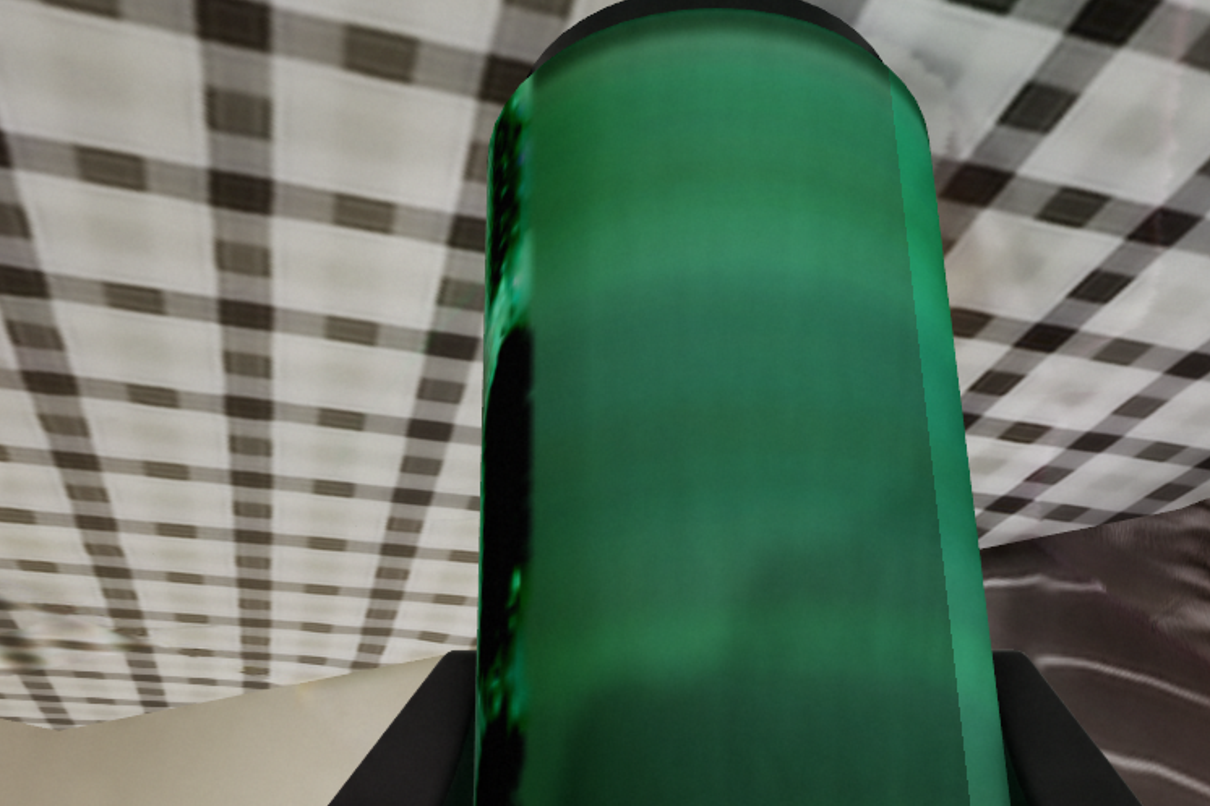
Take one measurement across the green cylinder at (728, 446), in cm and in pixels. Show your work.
Actual span: about 4.2 cm
Endpoints: (481, 446), (966, 446)
Span in the image = 966 - 481 = 485 px
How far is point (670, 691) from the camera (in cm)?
7.4
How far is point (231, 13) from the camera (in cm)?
16.0
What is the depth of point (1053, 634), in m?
0.33
